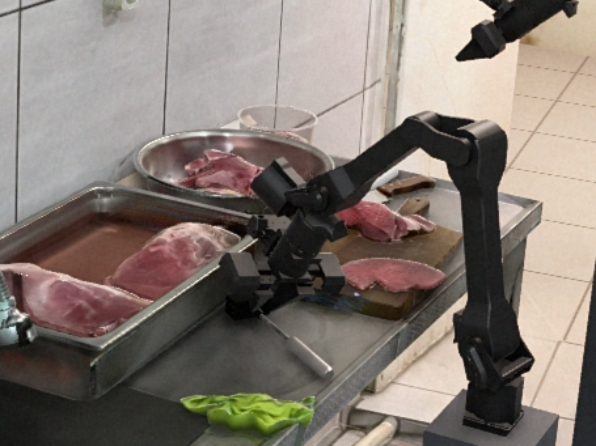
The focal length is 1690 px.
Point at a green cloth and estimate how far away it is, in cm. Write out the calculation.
Pixel: (260, 412)
Edge pixels: (191, 411), (311, 417)
Apparent size = √((311 − 191)² + (417 − 411)²) = 120 px
Actual size ≈ 15.8 cm
Depth = focal length × actual size ÷ apparent size = 1690 × 15.8 ÷ 120 = 222.5 cm
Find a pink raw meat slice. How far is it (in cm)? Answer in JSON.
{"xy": [367, 274], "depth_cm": 259.9}
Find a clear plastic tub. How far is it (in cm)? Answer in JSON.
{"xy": [260, 118], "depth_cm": 311.4}
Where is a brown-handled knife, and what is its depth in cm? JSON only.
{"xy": [381, 191], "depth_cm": 300.2}
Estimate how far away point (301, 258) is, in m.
2.361
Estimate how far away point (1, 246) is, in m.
2.447
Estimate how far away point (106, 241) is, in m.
2.604
